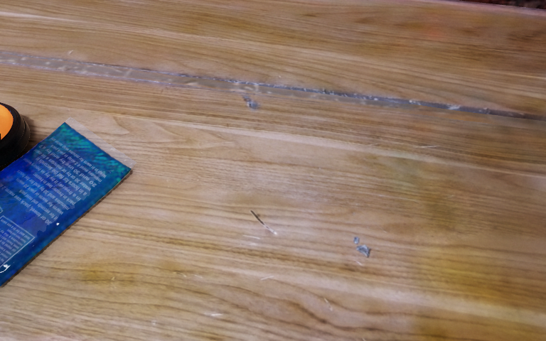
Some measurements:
please estimate depth for the surface at (x=154, y=212)
Use inches. Answer: ~17.5 inches
please estimate depth for the surface at (x=301, y=18)
Use inches. Answer: ~25.4 inches
please estimate depth for the surface at (x=84, y=140)
Use inches. Answer: ~19.4 inches
please estimate depth for the surface at (x=18, y=153)
Use inches. Answer: ~18.9 inches
please estimate depth for the surface at (x=306, y=160)
Use inches. Answer: ~19.1 inches
